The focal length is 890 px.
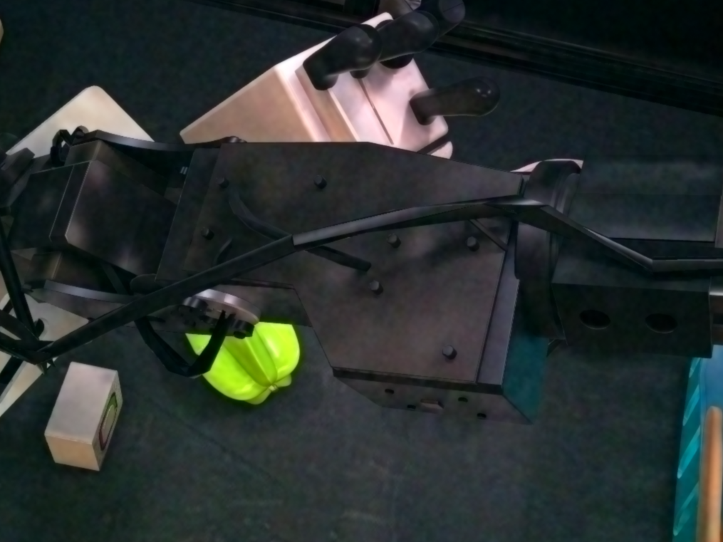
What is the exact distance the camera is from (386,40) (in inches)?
15.20

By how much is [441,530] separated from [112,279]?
23.1cm

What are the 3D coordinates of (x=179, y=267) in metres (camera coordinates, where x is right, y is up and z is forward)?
(-0.052, 0.001, 0.259)

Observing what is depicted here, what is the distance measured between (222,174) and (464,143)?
33.7 cm

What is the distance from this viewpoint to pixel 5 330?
0.337 m

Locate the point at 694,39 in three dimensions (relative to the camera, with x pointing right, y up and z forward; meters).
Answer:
(0.230, 0.160, 0.608)

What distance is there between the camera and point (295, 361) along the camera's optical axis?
43.5cm

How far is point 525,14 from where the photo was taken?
613 mm

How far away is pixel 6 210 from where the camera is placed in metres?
0.295

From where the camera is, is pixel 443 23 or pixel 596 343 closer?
pixel 596 343

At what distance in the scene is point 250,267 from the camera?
0.220 meters

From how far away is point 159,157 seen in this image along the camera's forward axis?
293 millimetres

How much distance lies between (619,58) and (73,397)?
42.9 centimetres

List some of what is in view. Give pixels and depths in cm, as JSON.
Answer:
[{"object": "toy knife", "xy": [424, 109], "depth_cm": 42.0}]

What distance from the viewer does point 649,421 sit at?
488 millimetres

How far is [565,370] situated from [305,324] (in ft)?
0.865

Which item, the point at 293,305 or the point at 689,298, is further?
the point at 293,305

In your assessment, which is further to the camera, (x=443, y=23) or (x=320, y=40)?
(x=320, y=40)
